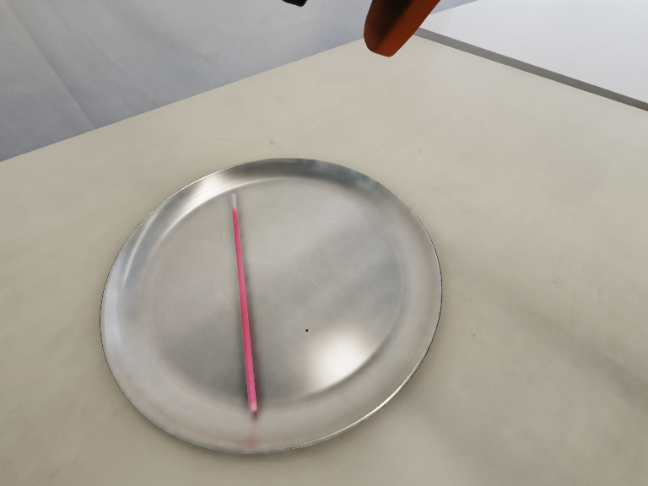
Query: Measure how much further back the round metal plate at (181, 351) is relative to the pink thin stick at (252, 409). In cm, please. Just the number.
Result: 2.8
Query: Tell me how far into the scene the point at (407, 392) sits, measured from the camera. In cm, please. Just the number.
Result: 19.0
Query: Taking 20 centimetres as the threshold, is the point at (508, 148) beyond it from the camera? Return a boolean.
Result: true
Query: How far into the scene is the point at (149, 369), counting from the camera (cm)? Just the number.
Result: 19.3
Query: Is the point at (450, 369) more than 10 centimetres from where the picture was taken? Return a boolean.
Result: true
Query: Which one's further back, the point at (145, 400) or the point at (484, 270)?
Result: point at (484, 270)
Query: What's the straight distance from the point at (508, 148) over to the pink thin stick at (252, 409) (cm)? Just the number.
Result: 39.1
